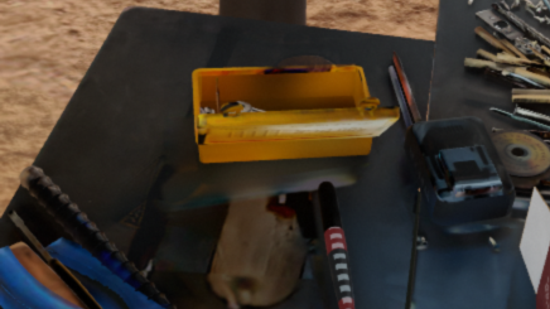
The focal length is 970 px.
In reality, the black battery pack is eight centimetres wide.
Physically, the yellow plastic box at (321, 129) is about seventeen centimetres in length.
